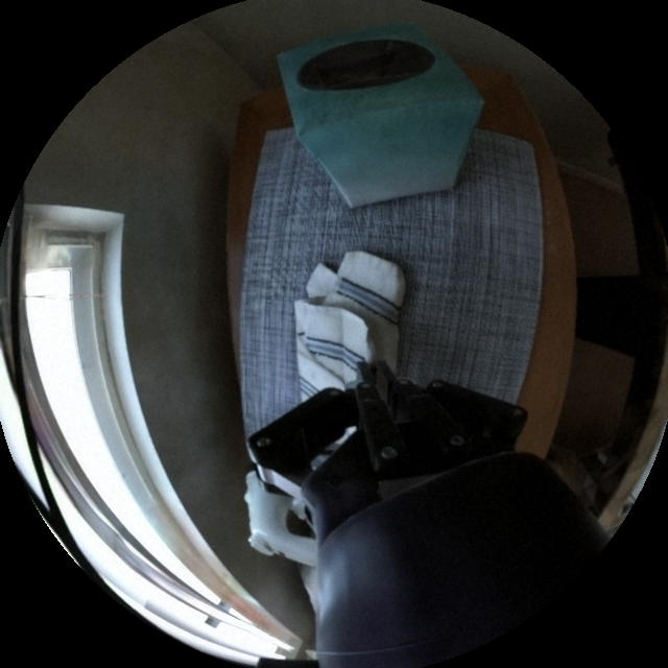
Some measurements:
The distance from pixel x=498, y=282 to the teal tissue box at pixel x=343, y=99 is 0.20 meters.
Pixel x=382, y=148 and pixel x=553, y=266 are 0.21 meters apart.
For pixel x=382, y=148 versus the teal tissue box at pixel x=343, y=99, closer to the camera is the teal tissue box at pixel x=343, y=99.
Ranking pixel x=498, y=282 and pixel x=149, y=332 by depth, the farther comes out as pixel x=149, y=332.
